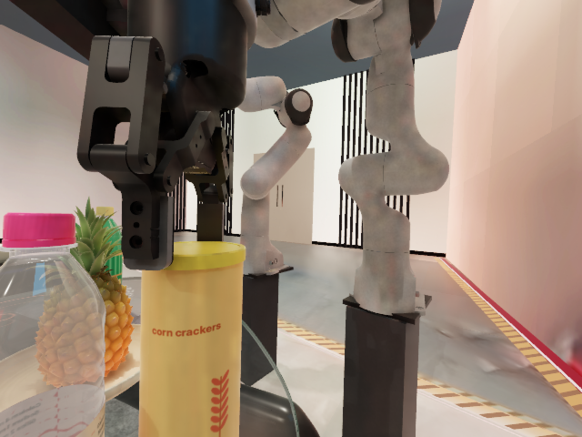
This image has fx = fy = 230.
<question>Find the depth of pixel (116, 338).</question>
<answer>31.4 cm</answer>
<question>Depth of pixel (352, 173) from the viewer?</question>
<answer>59.4 cm</answer>
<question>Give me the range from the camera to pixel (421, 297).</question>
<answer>63.7 cm</answer>
